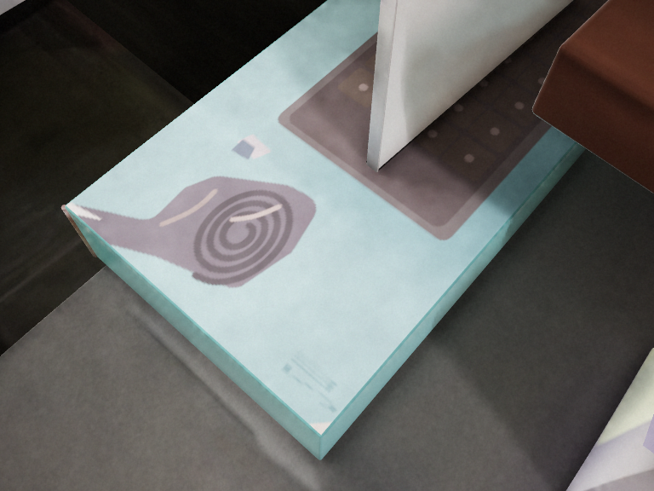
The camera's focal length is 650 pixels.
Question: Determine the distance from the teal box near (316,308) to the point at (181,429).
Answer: 3.4 in.

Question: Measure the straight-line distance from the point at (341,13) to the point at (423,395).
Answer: 7.8 in.

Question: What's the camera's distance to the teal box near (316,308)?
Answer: 10.4 in.

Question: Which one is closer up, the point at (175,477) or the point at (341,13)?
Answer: The point at (175,477).

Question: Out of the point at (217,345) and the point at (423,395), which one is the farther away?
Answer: The point at (423,395).

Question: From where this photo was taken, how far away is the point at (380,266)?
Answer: 10.7 in.

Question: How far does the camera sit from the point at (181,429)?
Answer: 11.4 in.

